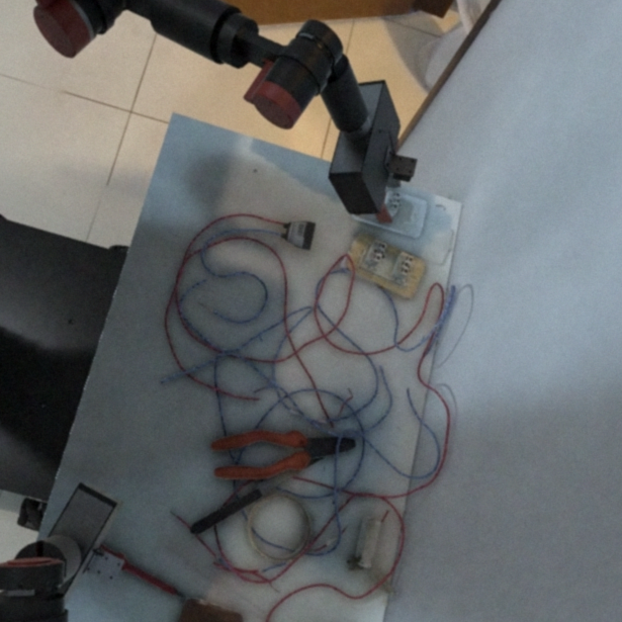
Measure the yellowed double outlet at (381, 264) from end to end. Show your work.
Physical size ≈ 11.5 cm
Edges: (349, 249), (419, 283)
Size in pixels = sqrt((419 - 349)^2 + (283 - 249)^2) = 78 px
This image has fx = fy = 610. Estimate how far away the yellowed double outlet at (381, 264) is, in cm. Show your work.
Depth = focal length * physical size / size in pixels = 610 * 11.5 / 78 = 89.9 cm
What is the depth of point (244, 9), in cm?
176.8
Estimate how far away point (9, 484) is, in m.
1.217
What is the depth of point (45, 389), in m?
1.263
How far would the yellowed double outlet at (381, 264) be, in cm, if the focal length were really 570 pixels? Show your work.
Depth = focal length * physical size / size in pixels = 570 * 11.5 / 78 = 84.0 cm
